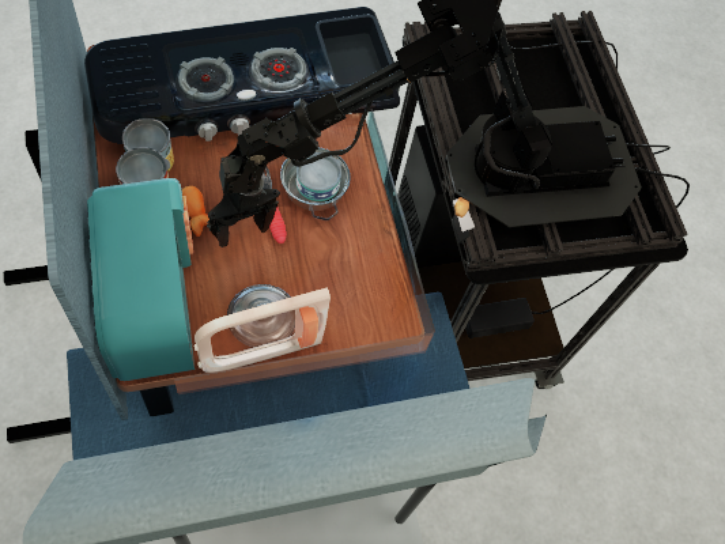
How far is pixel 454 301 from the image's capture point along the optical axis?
169.9 centimetres

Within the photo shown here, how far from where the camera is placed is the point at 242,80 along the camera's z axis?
3.948 ft

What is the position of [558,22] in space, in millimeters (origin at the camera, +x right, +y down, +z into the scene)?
(339, -432, 1378)

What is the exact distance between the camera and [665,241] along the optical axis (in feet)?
3.974

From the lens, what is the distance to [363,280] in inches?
43.76

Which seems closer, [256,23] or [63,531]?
[63,531]

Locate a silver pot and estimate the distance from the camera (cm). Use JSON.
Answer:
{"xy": [299, 201], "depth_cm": 113.8}

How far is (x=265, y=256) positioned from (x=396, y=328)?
0.210 meters

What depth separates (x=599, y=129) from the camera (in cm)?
118.1

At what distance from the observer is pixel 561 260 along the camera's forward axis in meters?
1.196

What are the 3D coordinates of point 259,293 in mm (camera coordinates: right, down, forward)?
(-140, 29, 1072)

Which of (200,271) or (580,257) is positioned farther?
(580,257)

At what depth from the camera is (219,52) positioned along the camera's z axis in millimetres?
1225

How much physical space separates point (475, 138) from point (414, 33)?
0.812 ft

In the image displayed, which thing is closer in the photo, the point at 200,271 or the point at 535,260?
the point at 200,271

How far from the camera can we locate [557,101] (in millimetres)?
1346

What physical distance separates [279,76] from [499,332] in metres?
0.748

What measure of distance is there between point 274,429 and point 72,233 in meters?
0.319
